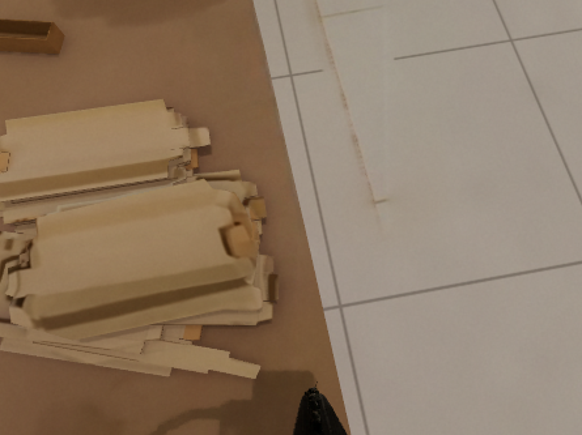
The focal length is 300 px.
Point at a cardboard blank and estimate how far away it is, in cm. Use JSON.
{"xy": [187, 271], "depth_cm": 22.5}
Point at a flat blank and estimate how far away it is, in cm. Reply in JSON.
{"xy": [90, 358], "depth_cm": 22.7}
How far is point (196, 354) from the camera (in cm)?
22.5
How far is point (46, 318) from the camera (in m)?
0.21
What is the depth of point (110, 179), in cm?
23.8
